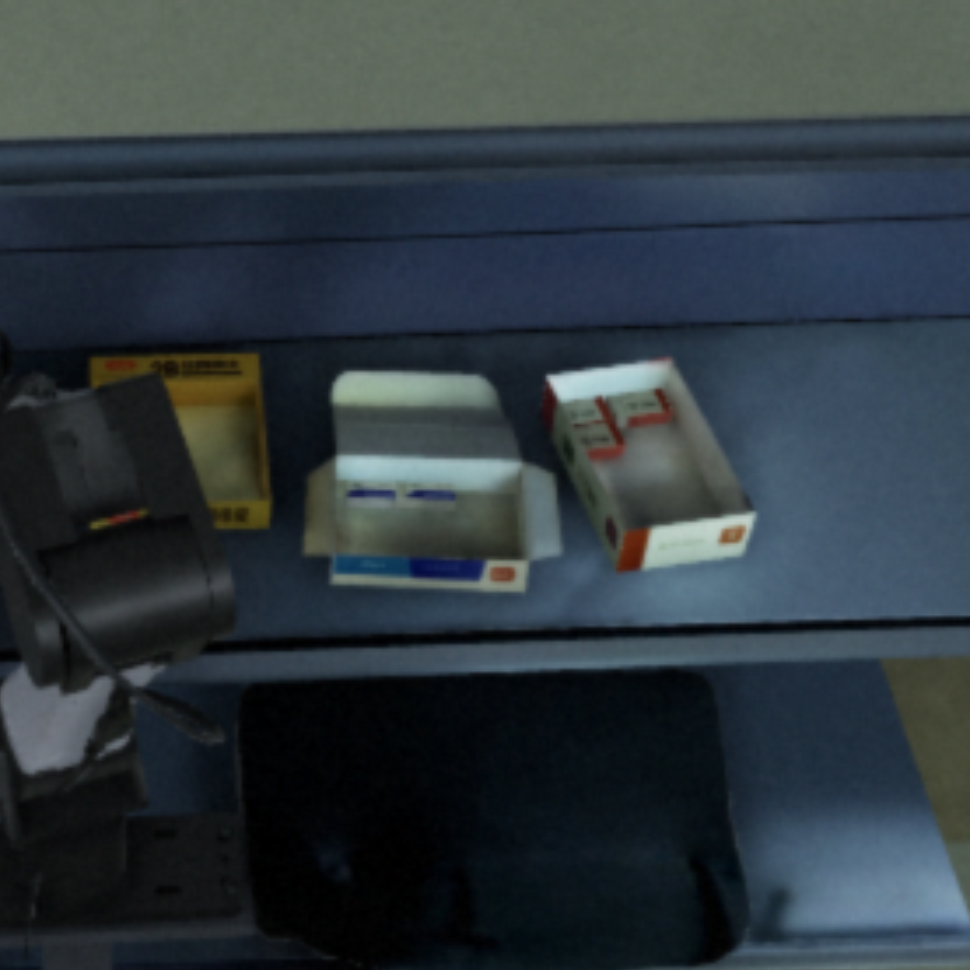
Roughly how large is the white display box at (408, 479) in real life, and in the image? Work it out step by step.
True size ≈ 17.3 cm
Endpoints: (308, 475), (556, 486)
Size in pixels = √((556 − 308)² + (486 − 475)²) = 248 px
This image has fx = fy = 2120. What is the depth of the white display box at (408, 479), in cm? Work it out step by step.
Depth = focal length × true size ÷ size in pixels = 2120 × 17.3 ÷ 248 = 147.9 cm
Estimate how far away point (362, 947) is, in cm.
168.0
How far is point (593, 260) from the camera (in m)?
1.59
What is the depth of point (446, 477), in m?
1.50
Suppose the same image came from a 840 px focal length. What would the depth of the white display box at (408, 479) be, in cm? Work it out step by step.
Depth = focal length × true size ÷ size in pixels = 840 × 17.3 ÷ 248 = 58.6 cm
